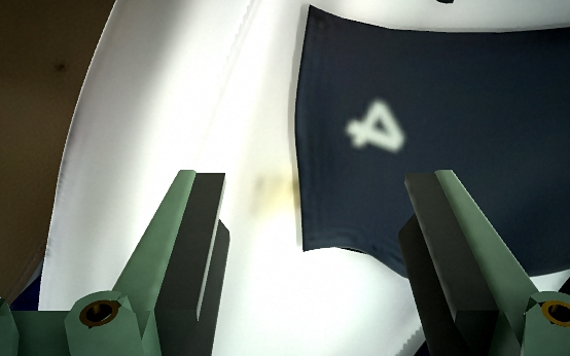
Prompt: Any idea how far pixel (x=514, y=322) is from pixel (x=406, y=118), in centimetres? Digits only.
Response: 15.9

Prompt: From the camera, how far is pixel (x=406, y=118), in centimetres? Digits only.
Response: 24.1

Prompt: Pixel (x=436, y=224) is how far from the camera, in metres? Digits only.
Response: 0.118

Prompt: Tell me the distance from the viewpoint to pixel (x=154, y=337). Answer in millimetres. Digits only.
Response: 97

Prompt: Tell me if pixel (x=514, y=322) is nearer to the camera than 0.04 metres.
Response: Nope

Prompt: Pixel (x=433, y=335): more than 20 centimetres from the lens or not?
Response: Nope

